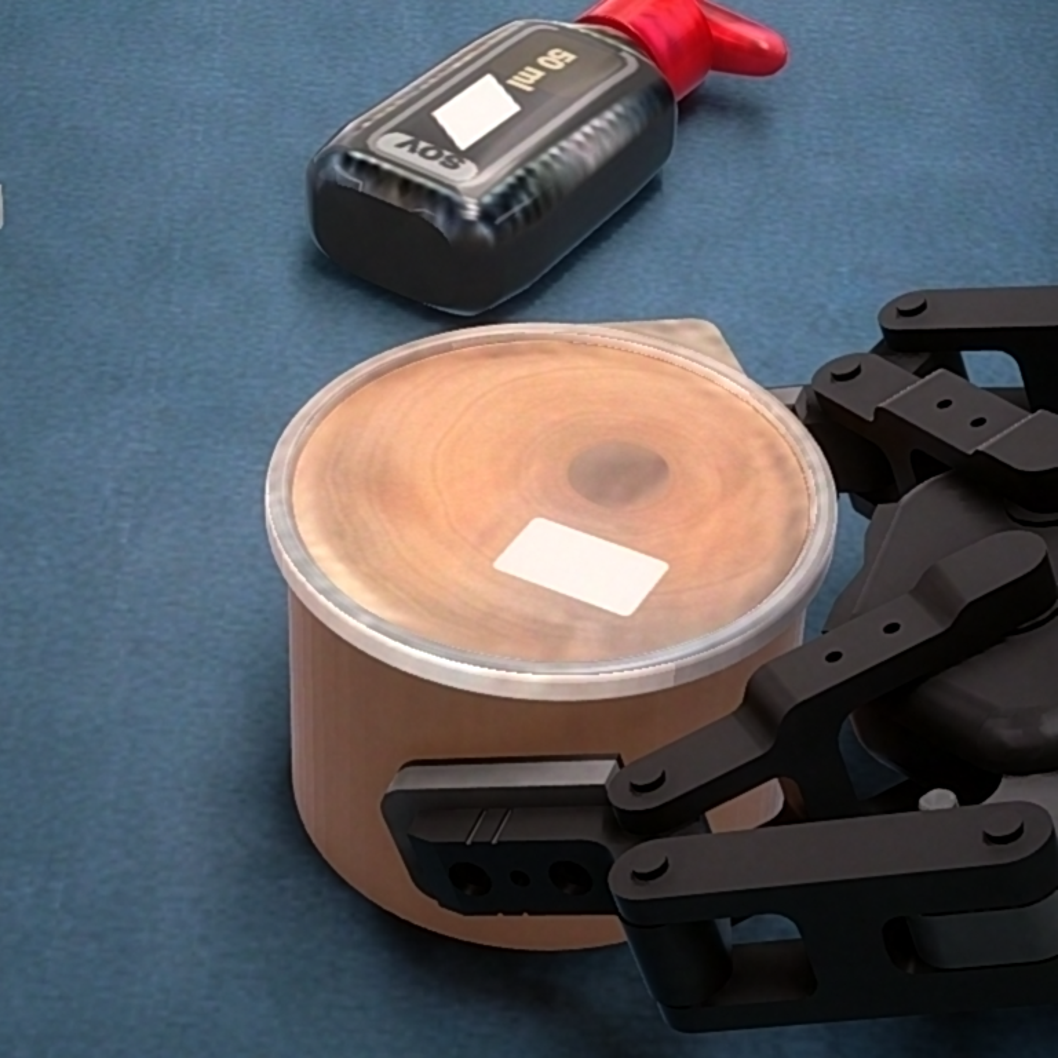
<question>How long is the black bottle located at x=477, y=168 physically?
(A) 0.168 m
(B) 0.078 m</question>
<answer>B</answer>
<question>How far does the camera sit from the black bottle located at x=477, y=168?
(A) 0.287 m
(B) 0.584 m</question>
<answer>B</answer>
